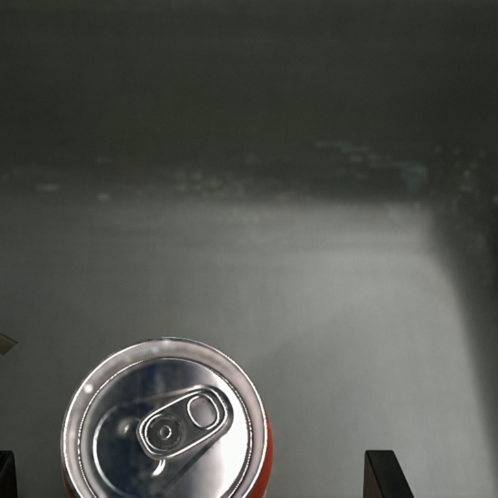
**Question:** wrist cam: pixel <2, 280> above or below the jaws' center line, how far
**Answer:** 0.9 cm up.

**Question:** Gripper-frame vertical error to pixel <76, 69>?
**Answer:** 10.1 cm up.

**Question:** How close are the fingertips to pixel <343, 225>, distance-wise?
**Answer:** Approx. 17.5 cm.

